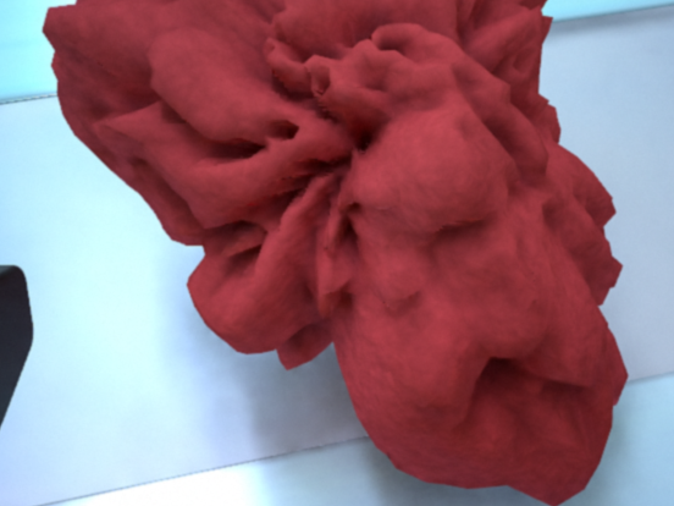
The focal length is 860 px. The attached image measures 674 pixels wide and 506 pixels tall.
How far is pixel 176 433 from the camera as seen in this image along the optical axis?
0.199 meters

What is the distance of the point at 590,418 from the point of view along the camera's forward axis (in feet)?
0.536

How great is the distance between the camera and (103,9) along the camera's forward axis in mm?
158

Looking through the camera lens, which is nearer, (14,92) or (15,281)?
(15,281)

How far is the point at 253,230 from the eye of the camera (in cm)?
16.0

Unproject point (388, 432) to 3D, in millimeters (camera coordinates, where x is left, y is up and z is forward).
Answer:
(-9, -32, 155)

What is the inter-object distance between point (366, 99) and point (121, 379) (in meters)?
0.099

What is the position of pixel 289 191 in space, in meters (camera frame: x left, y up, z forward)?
(0.009, 0.011, 0.160)

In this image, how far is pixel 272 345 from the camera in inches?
6.42

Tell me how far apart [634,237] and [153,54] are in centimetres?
14.1

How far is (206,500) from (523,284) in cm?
8.9

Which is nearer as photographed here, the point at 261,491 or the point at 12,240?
the point at 261,491

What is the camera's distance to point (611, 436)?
0.641 feet

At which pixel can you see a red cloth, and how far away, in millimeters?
[298,125], 152 millimeters

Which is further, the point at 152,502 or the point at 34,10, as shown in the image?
the point at 34,10

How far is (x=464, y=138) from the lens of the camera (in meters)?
0.137

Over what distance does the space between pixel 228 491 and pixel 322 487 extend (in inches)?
0.81

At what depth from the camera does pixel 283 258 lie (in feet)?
0.510
